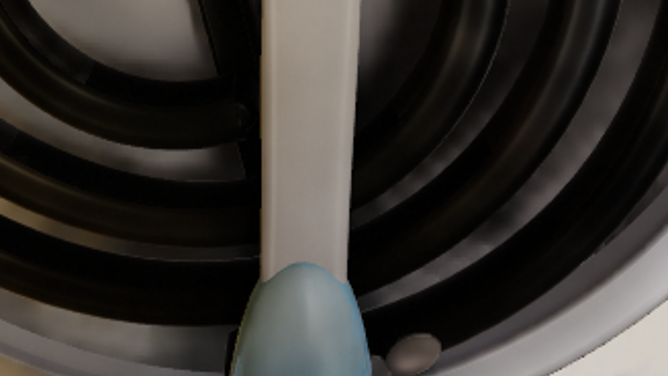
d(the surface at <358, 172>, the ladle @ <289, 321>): 1.7 centimeters
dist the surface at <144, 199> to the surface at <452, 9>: 3.8 centimeters
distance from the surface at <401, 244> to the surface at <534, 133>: 1.9 centimeters
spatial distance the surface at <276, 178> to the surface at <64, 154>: 2.5 centimeters
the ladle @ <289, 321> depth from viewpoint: 12.5 centimeters
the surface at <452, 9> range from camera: 11.6 centimeters
